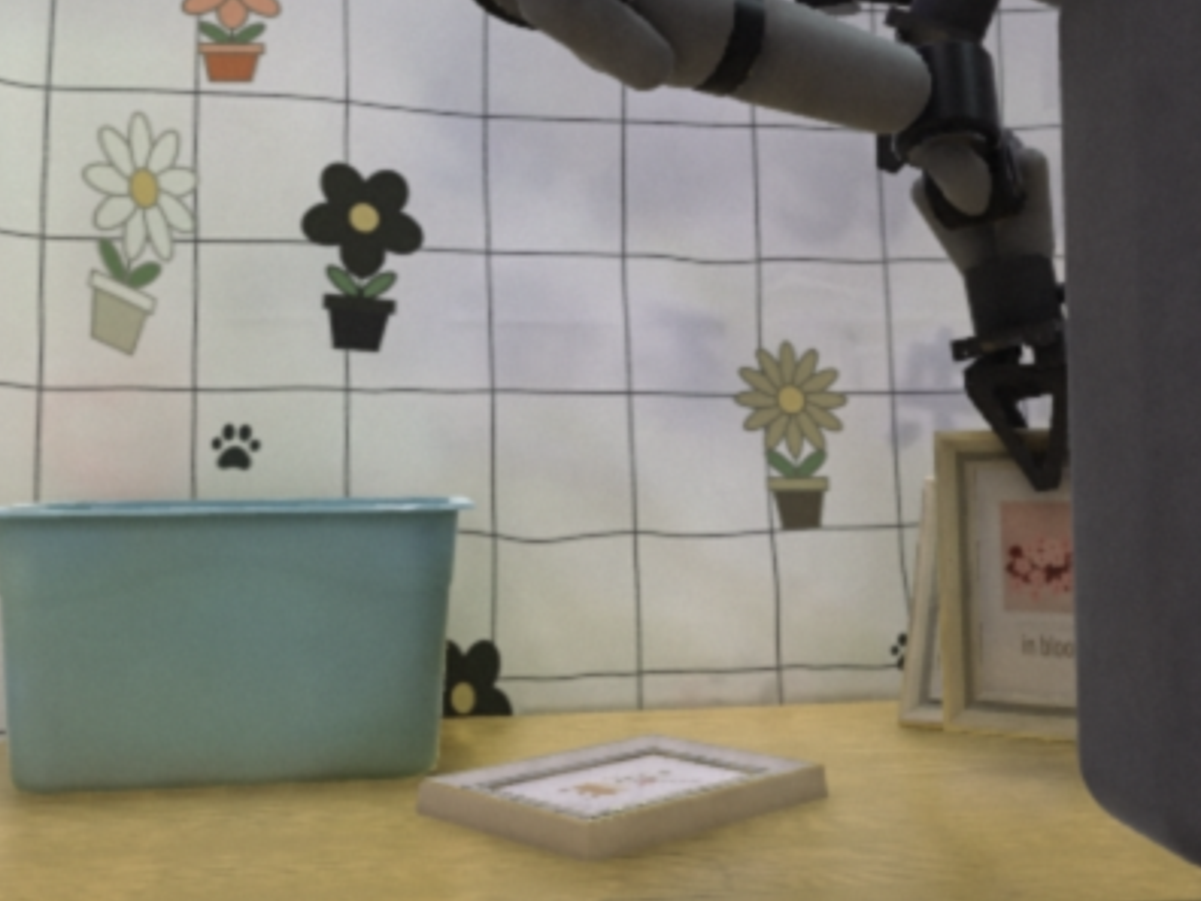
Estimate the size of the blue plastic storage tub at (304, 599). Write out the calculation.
Actual size ≈ 27.1 cm
Opposite edges: (0, 648), (445, 641)
Size in the image = √((445 - 0)² + (648 - 641)²) = 445 px
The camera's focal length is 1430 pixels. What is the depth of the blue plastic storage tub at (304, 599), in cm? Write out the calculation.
Depth = focal length · actual size / size in the image = 1430 · 27.1 / 445 = 87.1 cm
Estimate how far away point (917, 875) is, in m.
0.695
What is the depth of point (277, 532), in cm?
90.0
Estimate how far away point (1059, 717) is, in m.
0.895
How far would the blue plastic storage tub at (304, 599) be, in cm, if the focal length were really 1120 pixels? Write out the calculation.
Depth = focal length · actual size / size in the image = 1120 · 27.1 / 445 = 68.2 cm
